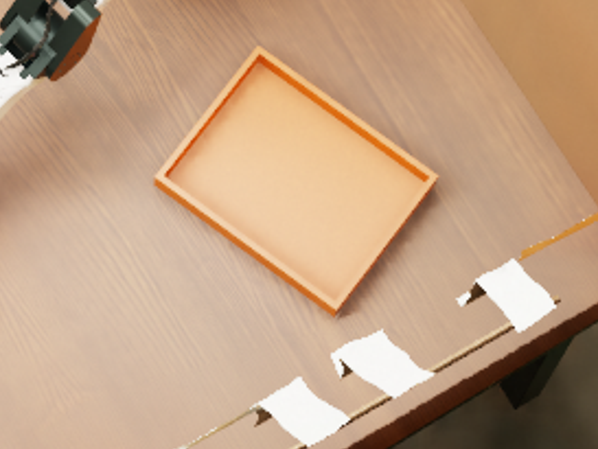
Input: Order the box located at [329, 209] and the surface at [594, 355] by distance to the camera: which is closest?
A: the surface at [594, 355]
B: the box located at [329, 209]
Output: B: the box located at [329, 209]
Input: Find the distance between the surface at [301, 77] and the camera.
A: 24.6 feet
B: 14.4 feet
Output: B: 14.4 feet
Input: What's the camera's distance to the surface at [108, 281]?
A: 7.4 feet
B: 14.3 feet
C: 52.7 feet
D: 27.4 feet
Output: B: 14.3 feet
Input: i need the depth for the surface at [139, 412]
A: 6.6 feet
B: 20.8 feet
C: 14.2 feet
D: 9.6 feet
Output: C: 14.2 feet
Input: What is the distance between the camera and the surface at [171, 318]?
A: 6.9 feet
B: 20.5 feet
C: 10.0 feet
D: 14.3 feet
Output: D: 14.3 feet
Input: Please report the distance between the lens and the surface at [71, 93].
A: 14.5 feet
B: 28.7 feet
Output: A: 14.5 feet
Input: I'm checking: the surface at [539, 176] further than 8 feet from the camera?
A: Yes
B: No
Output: A: Yes
